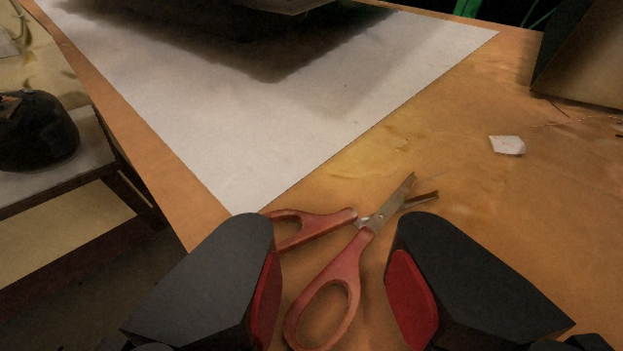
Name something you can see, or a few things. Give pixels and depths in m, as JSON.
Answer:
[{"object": "white sheet", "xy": [295, 76], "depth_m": 0.292}, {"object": "scissors", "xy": [343, 265], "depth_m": 0.127}, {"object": "white paper scrap", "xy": [501, 144], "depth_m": 0.204}]

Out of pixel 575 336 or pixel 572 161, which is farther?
pixel 572 161

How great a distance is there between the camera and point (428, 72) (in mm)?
299

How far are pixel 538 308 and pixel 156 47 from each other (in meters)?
0.489

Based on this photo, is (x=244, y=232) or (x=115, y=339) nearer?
(x=115, y=339)

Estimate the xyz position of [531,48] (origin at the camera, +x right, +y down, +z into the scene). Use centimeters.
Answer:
(34.4, -19.8, 35.9)

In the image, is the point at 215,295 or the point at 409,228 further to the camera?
the point at 409,228

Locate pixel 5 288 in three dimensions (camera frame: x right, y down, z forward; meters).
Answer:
(-1.352, 0.496, 1.015)

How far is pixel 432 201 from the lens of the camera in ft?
0.544

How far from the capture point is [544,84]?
25.0cm

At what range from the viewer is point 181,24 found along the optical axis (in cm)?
42.7

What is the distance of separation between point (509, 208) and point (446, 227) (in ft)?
0.339

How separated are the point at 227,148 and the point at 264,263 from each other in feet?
0.460

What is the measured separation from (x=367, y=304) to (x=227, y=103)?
229 mm

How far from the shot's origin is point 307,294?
0.117 m

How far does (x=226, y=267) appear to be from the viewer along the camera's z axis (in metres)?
0.083

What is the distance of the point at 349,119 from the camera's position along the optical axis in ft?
0.755

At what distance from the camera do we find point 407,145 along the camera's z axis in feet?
0.676
